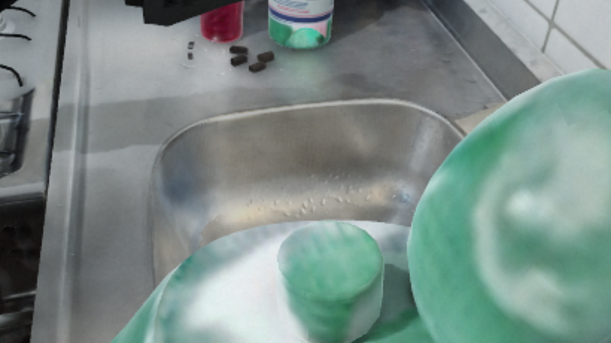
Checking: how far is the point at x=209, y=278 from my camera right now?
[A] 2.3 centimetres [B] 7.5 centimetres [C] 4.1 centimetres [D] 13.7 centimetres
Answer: B
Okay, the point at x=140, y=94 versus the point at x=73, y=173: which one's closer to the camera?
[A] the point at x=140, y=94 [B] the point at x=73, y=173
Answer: B
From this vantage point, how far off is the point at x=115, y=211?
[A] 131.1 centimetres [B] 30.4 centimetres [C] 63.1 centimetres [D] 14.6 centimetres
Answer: C
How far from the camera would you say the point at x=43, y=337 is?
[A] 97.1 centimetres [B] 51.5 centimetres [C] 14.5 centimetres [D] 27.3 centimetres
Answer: B
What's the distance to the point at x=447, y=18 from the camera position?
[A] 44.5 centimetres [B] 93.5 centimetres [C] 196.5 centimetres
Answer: B
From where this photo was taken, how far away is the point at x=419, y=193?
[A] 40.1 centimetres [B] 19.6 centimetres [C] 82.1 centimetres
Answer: C
